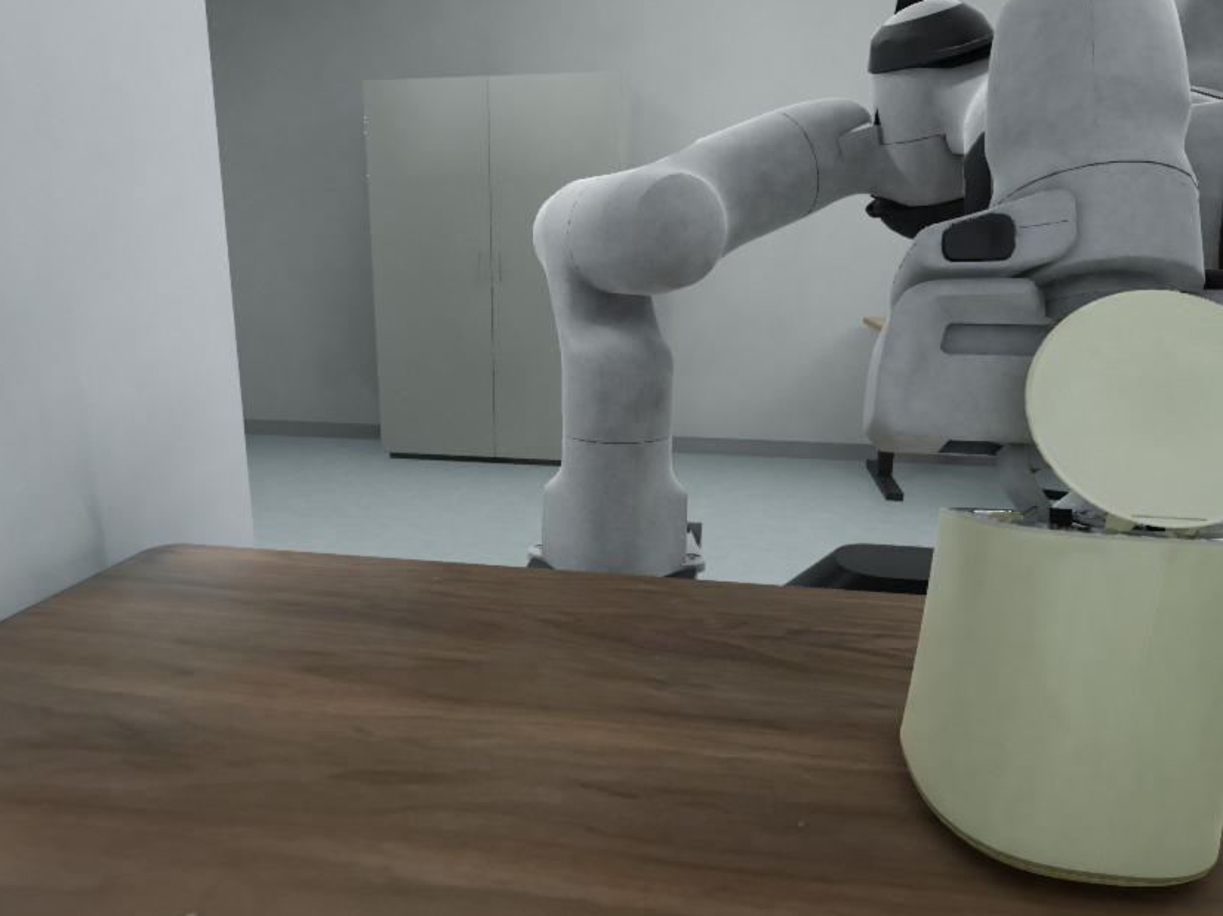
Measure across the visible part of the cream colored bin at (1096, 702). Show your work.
Real size ~ 25.0 cm
Edges: (1040, 868), (1159, 290)
Apparent size = sqrt((1159 - 1040)**2 + (868 - 290)**2) = 590 px
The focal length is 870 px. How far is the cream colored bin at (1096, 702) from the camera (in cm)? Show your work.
Depth = focal length * real size / apparent size = 870 * 25.0 / 590 = 36.9 cm
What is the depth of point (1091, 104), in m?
0.398
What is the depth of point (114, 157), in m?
0.758
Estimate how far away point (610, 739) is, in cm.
49.9
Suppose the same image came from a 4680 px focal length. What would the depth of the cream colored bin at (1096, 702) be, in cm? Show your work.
Depth = focal length * real size / apparent size = 4680 * 25.0 / 590 = 198.3 cm
